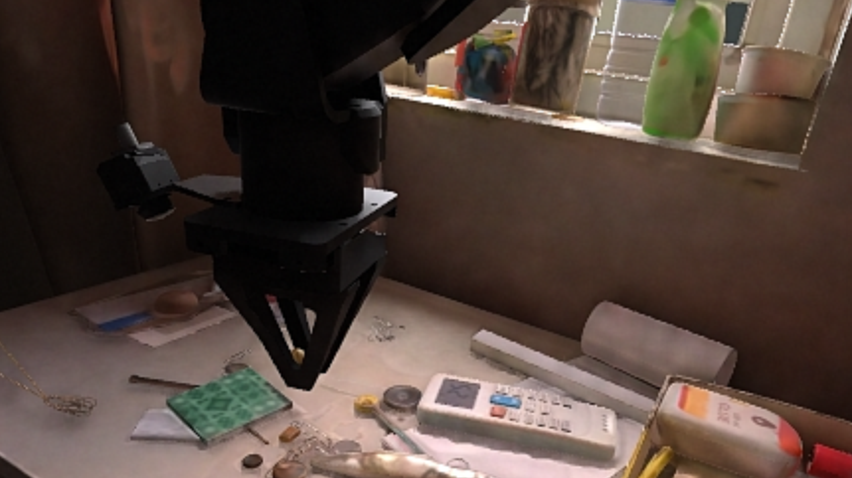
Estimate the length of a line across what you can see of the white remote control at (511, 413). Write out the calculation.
True span ≈ 14.6 cm
Opposite edges: (423, 396), (616, 435)
Span in the image = sqrt((616 - 423)^2 + (435 - 396)^2) = 197 px
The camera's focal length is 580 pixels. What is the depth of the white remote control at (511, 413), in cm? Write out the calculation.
Distance = focal length * true span / span in the image = 580 * 14.6 / 197 = 43.0 cm
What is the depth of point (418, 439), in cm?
41.3
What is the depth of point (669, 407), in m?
0.413
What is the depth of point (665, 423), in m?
0.405
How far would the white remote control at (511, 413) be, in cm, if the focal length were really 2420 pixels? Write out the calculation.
Distance = focal length * true span / span in the image = 2420 * 14.6 / 197 = 179.4 cm
